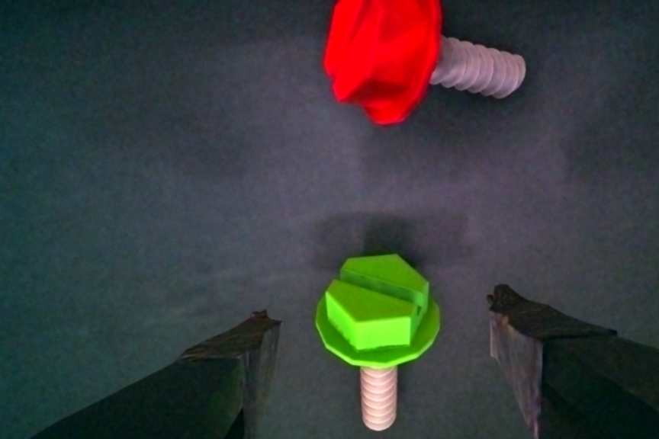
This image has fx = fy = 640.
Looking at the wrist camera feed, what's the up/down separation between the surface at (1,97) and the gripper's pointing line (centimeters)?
4.1 cm up
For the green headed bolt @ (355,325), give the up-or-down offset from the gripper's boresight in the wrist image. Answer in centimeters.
0.9 cm down
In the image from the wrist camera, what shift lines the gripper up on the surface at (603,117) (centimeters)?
6.3 cm to the right / 3.2 cm up
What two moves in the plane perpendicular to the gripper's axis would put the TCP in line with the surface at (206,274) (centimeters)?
4.9 cm to the left / 1.2 cm down
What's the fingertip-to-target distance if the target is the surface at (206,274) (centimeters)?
6.5 cm
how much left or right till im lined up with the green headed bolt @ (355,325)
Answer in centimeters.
0.6 cm to the left
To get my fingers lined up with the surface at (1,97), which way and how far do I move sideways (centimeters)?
9.3 cm to the left
